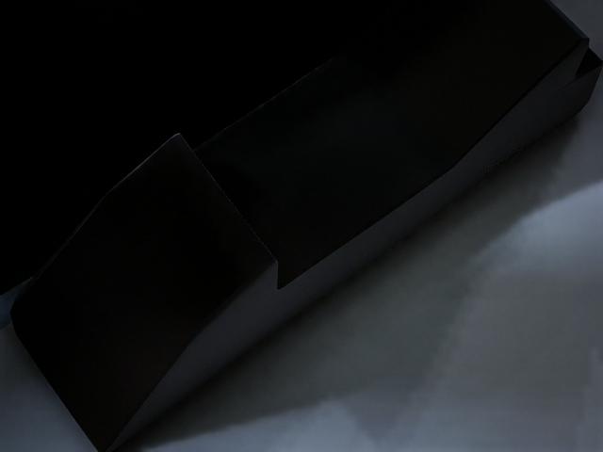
Q: distance camera the black holder at pixel x=343, y=163
[inches] Reply in plain English.
A: Estimated at 13.4 inches.
Q: Could you work out the distance between the black holder at pixel x=343, y=163 and the point at x=120, y=278 (inches)? Reply in plain English.
A: Straight line: 2.6 inches.
Q: What depth would a depth sensor at the camera report for the point at x=120, y=278 (inches)? Reply in plain English.
A: The camera is 12.5 inches from the point at x=120, y=278.
Q: For this image, determine the depth of the point at x=77, y=121. [inches] Reply in plain English.
A: About 13.5 inches from the camera.
Q: Depth to the point at x=431, y=137, please. [inches] Reply in plain English.
A: It's 13.6 inches away.
